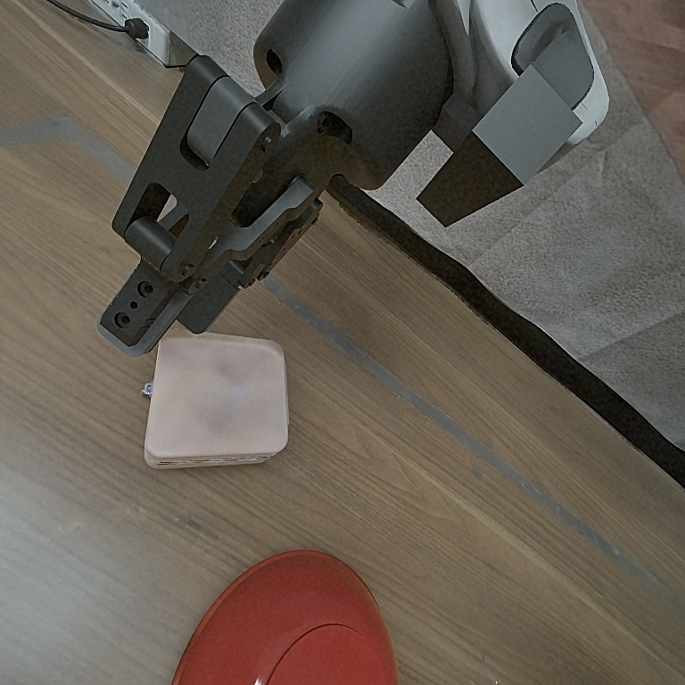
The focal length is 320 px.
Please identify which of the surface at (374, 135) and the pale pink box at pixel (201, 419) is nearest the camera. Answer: the surface at (374, 135)
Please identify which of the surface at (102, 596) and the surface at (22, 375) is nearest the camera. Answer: the surface at (102, 596)
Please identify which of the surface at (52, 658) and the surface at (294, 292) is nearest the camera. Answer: the surface at (52, 658)
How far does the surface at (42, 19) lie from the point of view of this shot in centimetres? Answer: approx. 40.4 cm
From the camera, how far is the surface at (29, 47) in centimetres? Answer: approx. 37.4 cm
